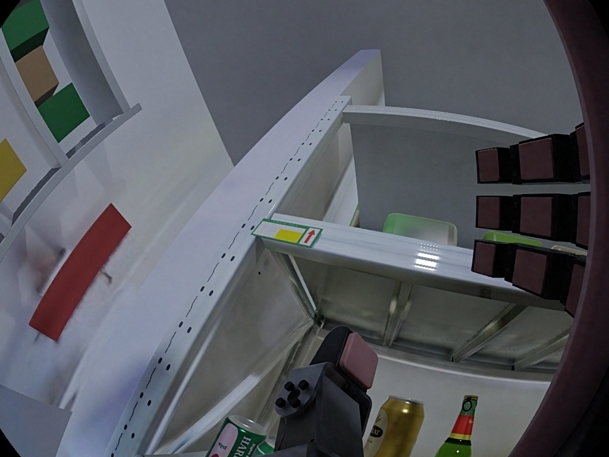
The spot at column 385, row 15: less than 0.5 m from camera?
No.
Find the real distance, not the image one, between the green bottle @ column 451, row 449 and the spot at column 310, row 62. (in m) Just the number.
1.883
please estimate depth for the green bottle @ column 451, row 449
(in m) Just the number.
0.246
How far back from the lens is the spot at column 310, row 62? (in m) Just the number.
1.413
